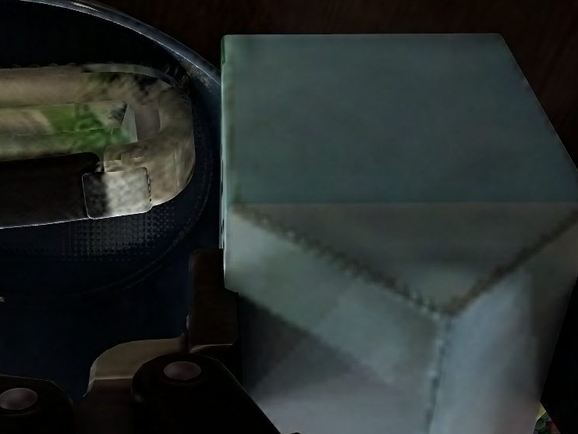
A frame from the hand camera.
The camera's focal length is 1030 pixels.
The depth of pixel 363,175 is 5.7 inches.
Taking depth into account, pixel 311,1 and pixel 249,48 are 6.2 inches apart.
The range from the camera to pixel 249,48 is 7.0 inches.
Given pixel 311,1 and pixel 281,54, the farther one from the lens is pixel 311,1.
